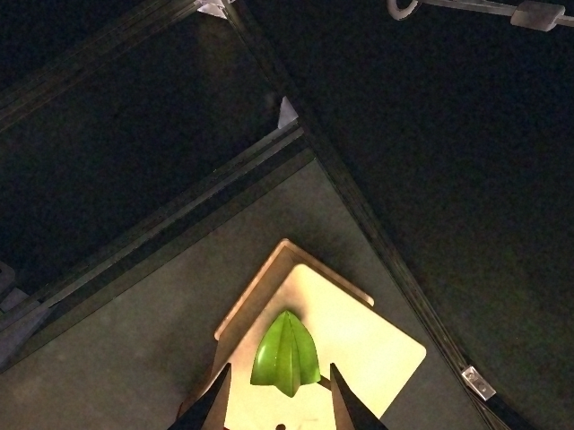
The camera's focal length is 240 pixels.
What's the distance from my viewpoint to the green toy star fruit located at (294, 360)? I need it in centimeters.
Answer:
~16.4 centimeters
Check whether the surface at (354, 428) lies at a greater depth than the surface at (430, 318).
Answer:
no
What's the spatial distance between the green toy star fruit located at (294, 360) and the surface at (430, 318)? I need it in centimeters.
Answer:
~25.5 centimeters
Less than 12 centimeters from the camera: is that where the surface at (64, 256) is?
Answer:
no
